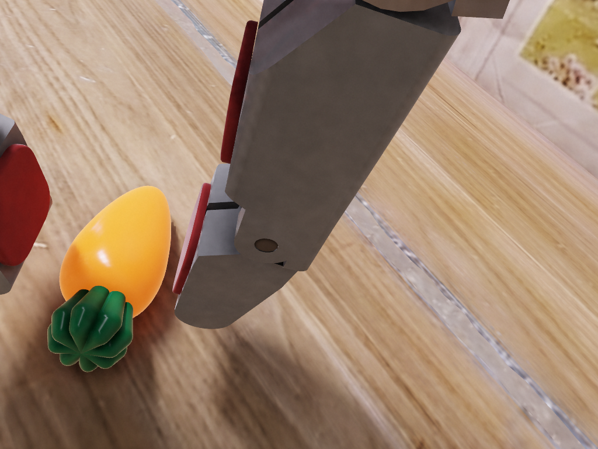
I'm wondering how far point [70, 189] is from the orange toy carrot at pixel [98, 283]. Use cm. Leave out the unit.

8.4

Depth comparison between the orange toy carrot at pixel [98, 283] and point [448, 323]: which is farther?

point [448, 323]

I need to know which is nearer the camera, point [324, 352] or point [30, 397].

point [30, 397]

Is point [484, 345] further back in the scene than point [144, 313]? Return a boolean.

true

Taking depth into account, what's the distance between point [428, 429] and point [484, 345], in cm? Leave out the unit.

6.4

